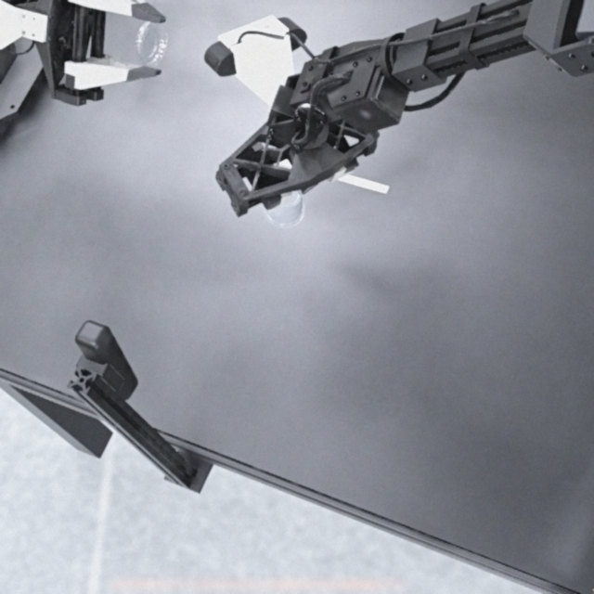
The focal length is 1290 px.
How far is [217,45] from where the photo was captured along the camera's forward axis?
1.155 meters

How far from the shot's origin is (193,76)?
4.766 feet

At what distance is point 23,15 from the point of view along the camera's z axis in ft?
4.101

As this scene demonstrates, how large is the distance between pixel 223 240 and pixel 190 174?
0.314ft

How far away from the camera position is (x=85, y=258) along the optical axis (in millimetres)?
1383

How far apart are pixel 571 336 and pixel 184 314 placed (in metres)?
0.391

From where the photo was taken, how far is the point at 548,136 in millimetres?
1305

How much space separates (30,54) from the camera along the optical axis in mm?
1480

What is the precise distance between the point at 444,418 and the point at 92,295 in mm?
403

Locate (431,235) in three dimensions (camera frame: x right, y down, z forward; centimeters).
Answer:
(13.4, -6.2, 129.1)

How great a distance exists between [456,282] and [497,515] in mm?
237

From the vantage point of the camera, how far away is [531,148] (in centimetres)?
130.5

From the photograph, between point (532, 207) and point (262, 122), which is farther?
point (262, 122)

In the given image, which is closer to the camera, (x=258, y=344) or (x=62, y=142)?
(x=258, y=344)

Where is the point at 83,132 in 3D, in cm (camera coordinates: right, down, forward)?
(-24.2, -18.6, 145.8)

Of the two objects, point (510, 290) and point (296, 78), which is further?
point (510, 290)

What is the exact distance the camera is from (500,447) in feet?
3.868
